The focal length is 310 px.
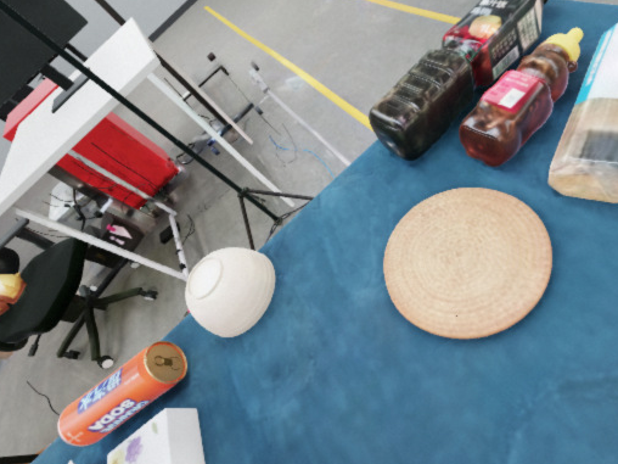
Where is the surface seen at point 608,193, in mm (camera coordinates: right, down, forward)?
(250, -33, 215)

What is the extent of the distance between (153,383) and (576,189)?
1.550 feet

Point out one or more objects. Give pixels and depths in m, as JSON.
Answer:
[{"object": "woven mat", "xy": [454, 262], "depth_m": 0.268}, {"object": "beige bowl", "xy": [213, 292], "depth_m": 0.367}, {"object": "clear bottle", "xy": [616, 168], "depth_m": 0.194}, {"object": "brown sauce bottle", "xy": [490, 128], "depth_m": 0.273}, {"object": "large dark bottle", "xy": [475, 48], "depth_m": 0.320}]

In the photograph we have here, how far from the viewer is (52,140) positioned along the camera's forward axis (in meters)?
1.30

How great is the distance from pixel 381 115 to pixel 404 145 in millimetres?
43

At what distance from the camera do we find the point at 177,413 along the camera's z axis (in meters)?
0.35

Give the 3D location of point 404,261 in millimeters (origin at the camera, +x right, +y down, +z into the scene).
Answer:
(101, 30, 299)

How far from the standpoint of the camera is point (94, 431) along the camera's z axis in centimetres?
39.3

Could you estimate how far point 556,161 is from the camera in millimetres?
226

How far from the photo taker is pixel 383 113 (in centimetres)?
34.2

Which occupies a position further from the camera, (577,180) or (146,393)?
(146,393)

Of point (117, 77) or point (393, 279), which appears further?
point (117, 77)

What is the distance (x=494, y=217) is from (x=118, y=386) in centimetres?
44.3

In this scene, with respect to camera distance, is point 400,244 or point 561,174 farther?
point 400,244

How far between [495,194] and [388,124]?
0.14m

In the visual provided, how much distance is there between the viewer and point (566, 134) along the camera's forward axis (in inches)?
9.12

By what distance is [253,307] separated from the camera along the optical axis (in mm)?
373

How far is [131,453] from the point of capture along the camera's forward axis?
0.34 m
